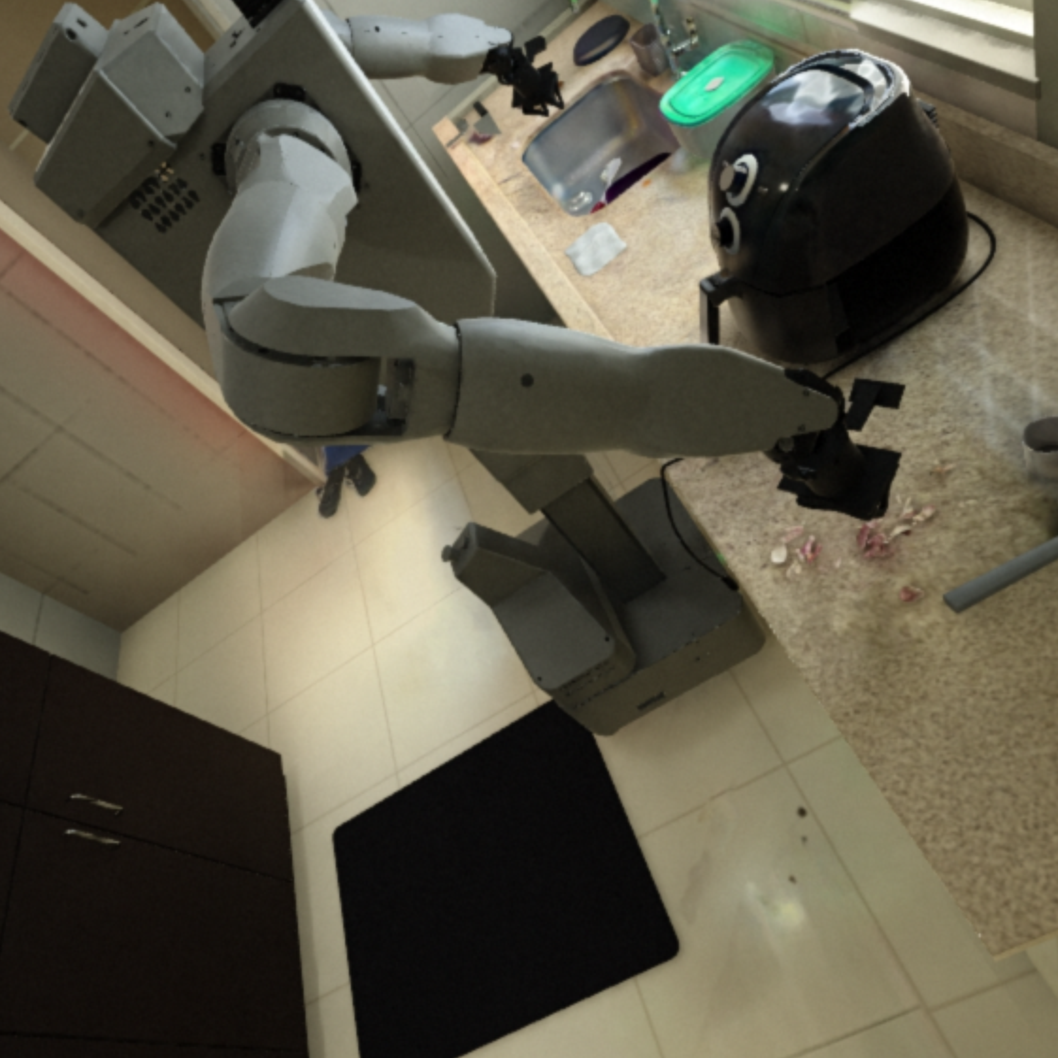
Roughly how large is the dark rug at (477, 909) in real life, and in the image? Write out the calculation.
Actual size: about 72.9 cm
Edge pixels: (417, 779), (530, 1023)
Apparent size = sqrt((530 - 417)^2 + (1023 - 779)^2) = 269 px
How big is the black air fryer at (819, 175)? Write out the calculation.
Actual size: about 35.6 cm
Edge pixels: (754, 96), (927, 304)
Apparent size = sqrt((927 - 754)^2 + (304 - 96)^2) = 271 px
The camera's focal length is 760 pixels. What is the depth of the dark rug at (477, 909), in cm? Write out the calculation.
Depth = focal length * actual size / apparent size = 760 * 72.9 / 269 = 206.0 cm
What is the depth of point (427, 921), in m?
2.008
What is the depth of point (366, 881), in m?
2.179
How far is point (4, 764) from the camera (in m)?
1.672
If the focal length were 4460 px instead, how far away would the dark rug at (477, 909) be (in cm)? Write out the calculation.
Depth = focal length * actual size / apparent size = 4460 * 72.9 / 269 = 1208.7 cm
